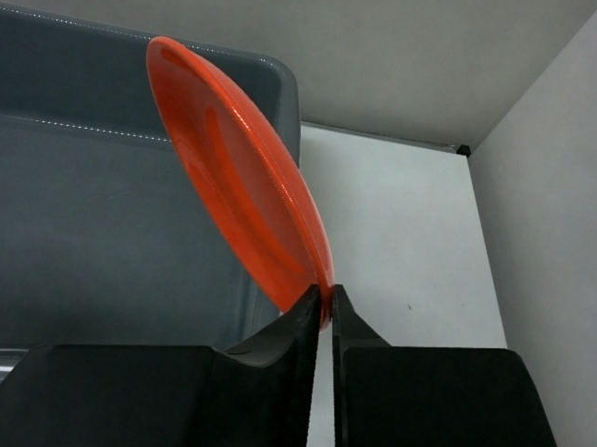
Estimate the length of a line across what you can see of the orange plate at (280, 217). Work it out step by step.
True size ≈ 12.0 cm
Edges: (163, 37), (330, 322)
Apparent size = √((330 - 163)² + (322 - 37)²) = 330 px
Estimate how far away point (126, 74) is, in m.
0.404
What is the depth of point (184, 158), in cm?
21.3
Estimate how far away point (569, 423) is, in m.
0.403
